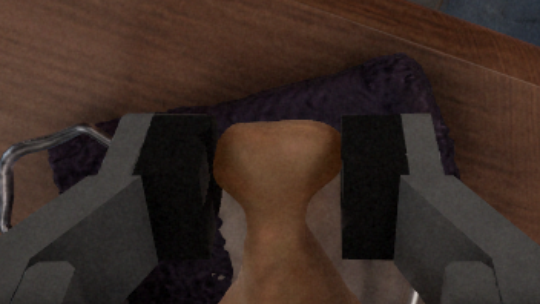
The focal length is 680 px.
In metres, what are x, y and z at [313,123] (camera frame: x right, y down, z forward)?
(0.007, -0.005, 0.110)

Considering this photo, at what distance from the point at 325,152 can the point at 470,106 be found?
97 millimetres

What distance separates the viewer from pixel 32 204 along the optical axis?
0.690 ft

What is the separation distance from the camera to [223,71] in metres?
0.191

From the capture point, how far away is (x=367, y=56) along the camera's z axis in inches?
7.38

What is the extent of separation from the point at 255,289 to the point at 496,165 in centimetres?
10.6

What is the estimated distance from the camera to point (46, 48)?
0.192 metres

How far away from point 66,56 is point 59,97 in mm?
12

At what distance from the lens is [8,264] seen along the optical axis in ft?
0.281

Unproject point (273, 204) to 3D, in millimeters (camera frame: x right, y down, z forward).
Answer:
(1, 8, 111)

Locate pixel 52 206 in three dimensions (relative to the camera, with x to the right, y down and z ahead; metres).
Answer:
(-0.029, 0.007, 0.094)

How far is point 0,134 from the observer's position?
0.664 ft

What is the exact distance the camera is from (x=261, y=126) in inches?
4.36

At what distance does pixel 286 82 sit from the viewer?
0.629ft

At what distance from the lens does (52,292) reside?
82 mm
